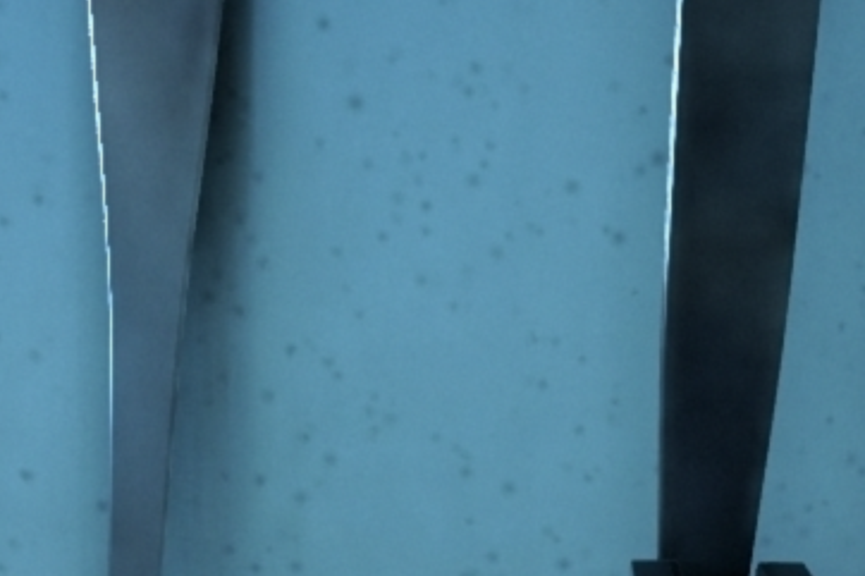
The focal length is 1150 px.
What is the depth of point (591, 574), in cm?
22.1
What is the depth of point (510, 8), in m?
0.194
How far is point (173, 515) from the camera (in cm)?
21.8
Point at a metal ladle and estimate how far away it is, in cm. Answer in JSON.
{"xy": [710, 407], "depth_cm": 15.9}
